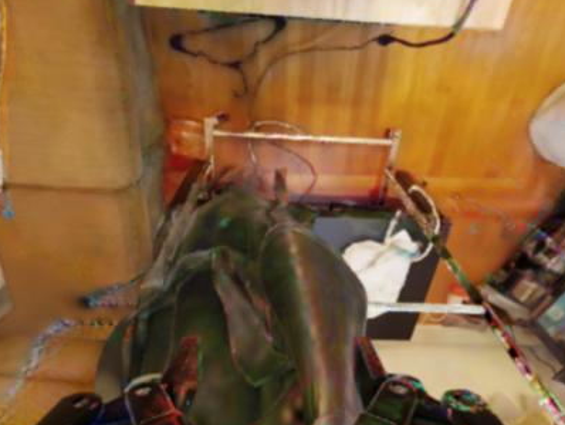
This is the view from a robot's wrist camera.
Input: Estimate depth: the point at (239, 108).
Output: 1.36 metres
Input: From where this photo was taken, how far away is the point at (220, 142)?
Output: 1.42 metres
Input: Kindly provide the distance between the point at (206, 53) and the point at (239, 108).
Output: 0.22 metres
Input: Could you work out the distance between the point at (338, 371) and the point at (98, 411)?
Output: 0.28 metres
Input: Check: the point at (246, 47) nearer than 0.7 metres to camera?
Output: no
